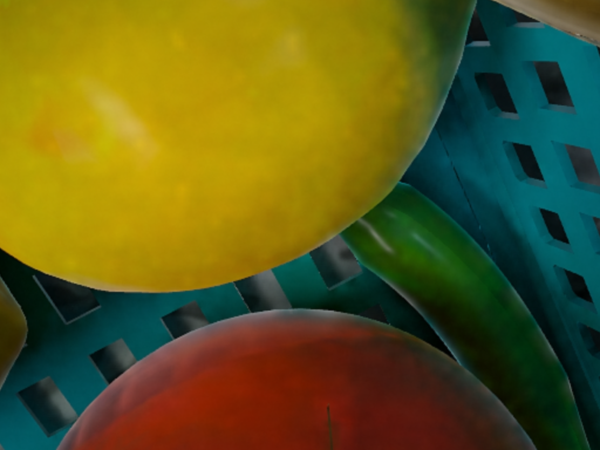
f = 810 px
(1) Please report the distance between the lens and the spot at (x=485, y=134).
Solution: 132 mm, roughly.
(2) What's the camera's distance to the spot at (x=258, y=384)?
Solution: About 92 mm.
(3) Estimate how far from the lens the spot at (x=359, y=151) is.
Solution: It's roughly 82 mm from the lens.
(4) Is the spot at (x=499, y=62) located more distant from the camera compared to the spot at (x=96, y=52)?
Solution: Yes
